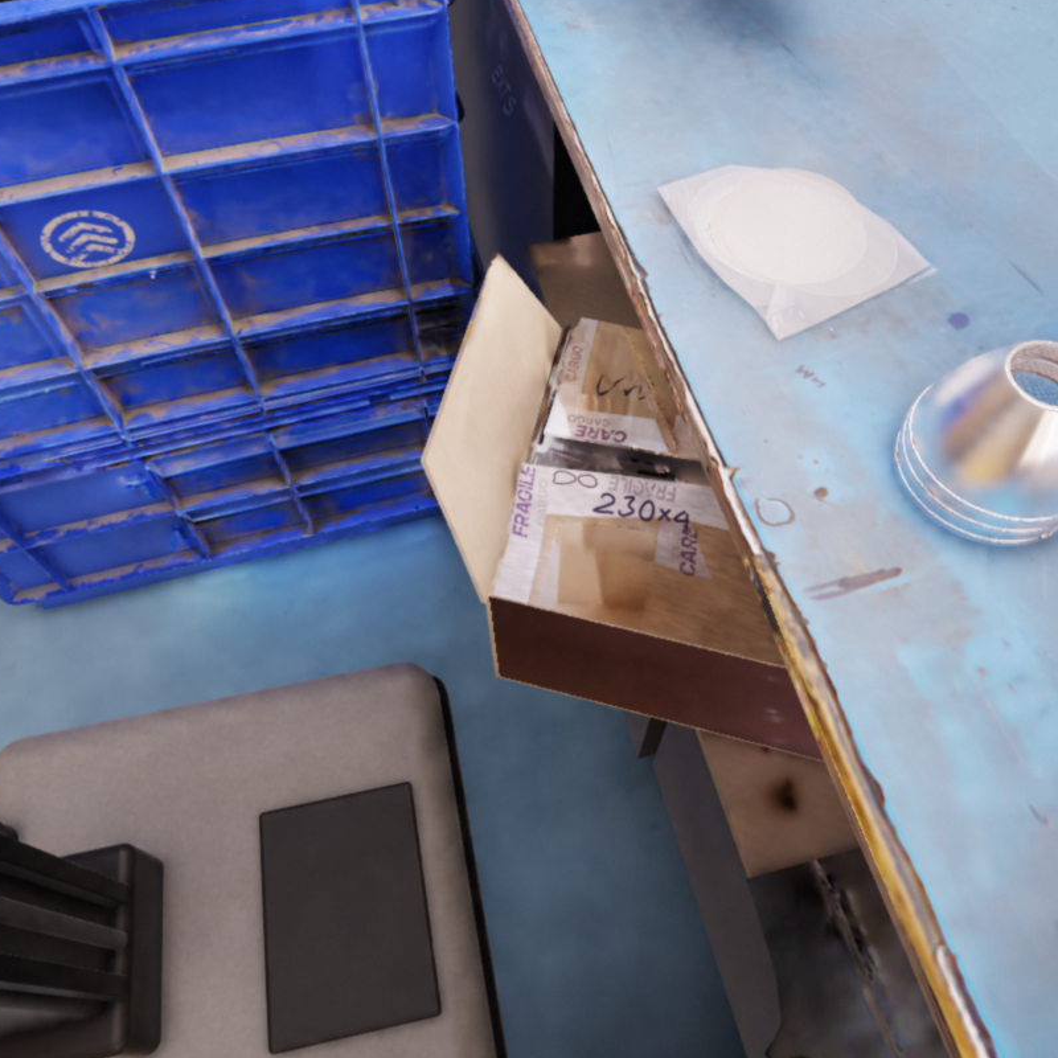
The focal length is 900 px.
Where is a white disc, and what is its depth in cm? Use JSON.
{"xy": [820, 242], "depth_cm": 42.8}
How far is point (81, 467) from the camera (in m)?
0.99
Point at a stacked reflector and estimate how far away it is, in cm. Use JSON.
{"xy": [980, 427], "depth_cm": 32.5}
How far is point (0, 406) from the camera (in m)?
0.91
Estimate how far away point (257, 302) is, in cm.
89.1
